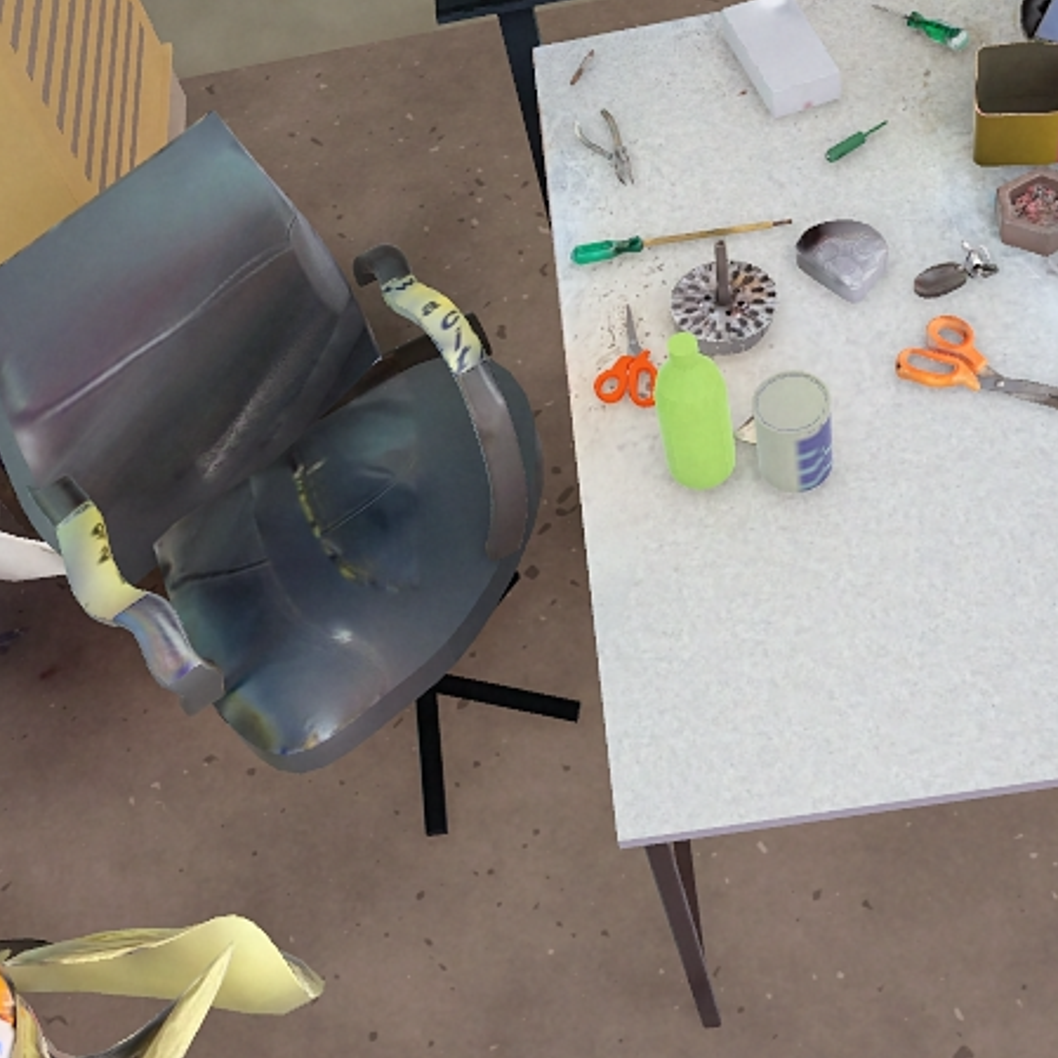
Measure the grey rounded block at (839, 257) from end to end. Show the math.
Physical size: about 9.5 cm
Edge pixels: (822, 284), (863, 224)
Size in pixels = sqrt((863 - 822)^2 + (284 - 224)^2) = 73 px
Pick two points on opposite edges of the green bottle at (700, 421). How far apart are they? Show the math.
Physical size: about 8.0 cm
Edge pixels: (659, 430), (730, 415)
Size in pixels = sqrt((730 - 659)^2 + (430 - 415)^2) = 73 px
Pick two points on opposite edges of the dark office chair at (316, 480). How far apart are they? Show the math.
Physical size: about 60.7 cm
Edge pixels: (115, 626), (492, 353)
Size in pixels = sqrt((492 - 115)^2 + (626 - 353)^2) = 465 px
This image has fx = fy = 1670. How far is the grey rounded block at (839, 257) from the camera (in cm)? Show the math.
Distance = focal length * physical size / size in pixels = 1670 * 9.5 / 73 = 217.3 cm
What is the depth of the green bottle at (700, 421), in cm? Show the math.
Distance = focal length * physical size / size in pixels = 1670 * 8.0 / 73 = 183.0 cm
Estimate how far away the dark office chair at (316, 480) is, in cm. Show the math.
Distance = focal length * physical size / size in pixels = 1670 * 60.7 / 465 = 218.0 cm
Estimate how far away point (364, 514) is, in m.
2.366
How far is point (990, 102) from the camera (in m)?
2.175
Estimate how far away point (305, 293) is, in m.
2.326
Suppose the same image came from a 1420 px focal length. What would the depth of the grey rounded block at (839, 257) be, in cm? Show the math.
Distance = focal length * physical size / size in pixels = 1420 * 9.5 / 73 = 184.8 cm
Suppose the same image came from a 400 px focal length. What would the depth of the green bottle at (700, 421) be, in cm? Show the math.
Distance = focal length * physical size / size in pixels = 400 * 8.0 / 73 = 43.8 cm
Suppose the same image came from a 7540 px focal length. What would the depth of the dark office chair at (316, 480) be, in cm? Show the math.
Distance = focal length * physical size / size in pixels = 7540 * 60.7 / 465 = 984.3 cm
